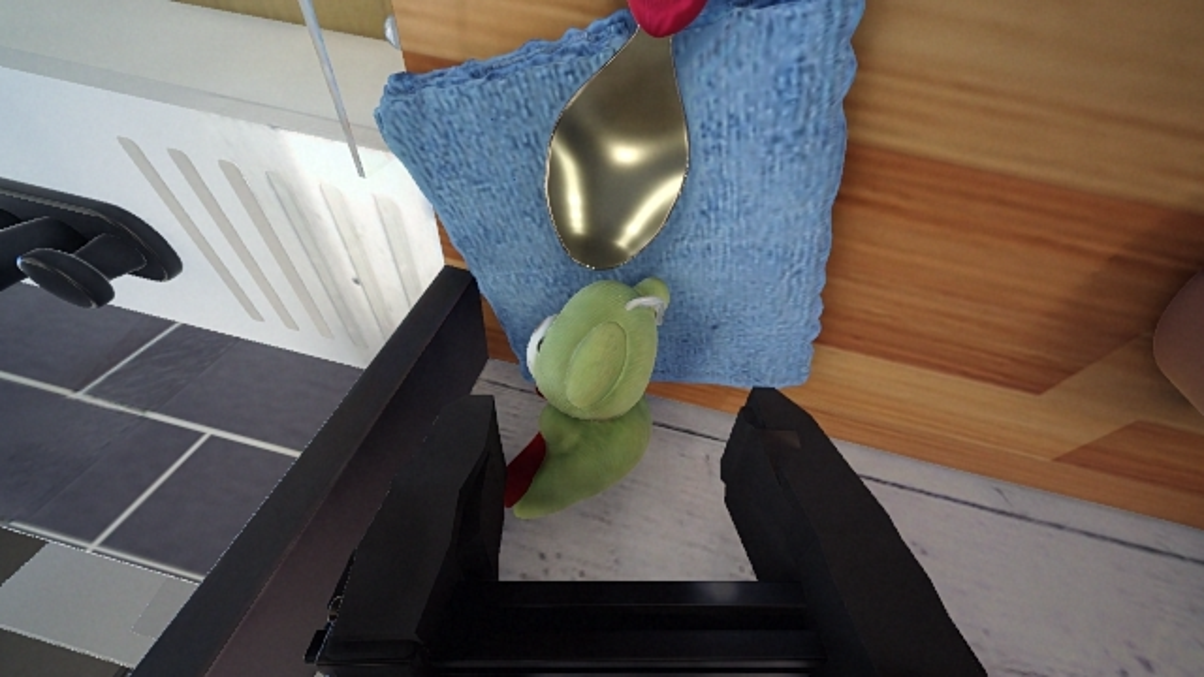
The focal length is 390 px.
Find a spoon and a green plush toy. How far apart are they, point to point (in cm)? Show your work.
Spoon: pixel (612, 215), depth ≈ 9.7 cm
Green plush toy: pixel (587, 363), depth ≈ 7.9 cm
Difference across the image ≈ 3.6 cm
Depth difference = 9.7 - 7.9 = 1.8 cm
Straight-line distance = sqrt(difference across the image^2 + depth difference^2) = sqrt(3.6^2 + 1.8^2) = 4.0 cm
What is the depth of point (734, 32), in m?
0.071
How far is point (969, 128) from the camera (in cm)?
8.0
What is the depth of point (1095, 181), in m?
0.082
